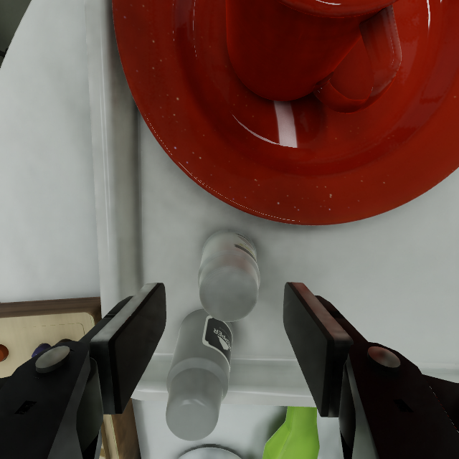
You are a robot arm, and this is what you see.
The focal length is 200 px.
**Where is the point at (34, 107) relative to my fingertips, in my own frame?**
Left: 147 millimeters / up: 114 millimeters / forward: 82 millimeters

**Report fingertip-to-red mug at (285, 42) range.**
Roughly 120 millimeters

**fingertips—the gray shaker bottle at (206, 353) distance?**
Roughly 60 millimeters

**Is the gripper pointing at the point at (171, 273) tightly enough, meaning within 21 millimeters?**
Nope

**Would a 94 millimeters advance of the TCP along its approach vector fall short of the point at (159, 127)?**
Nope

**Before grasping the point at (159, 127), should you move the gripper right?**
Nope

